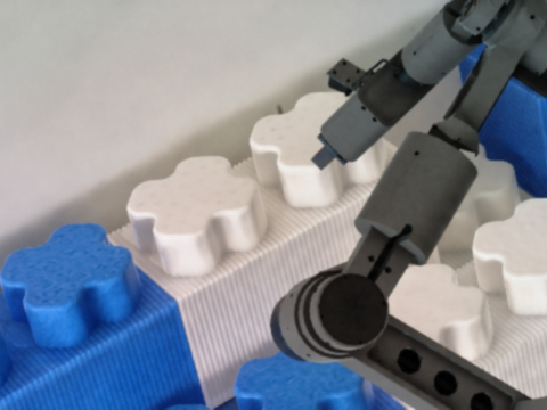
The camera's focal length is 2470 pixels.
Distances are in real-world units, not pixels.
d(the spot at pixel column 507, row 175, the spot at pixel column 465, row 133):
0.57 metres.
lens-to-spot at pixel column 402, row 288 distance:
2.57 metres.
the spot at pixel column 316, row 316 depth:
2.09 metres.
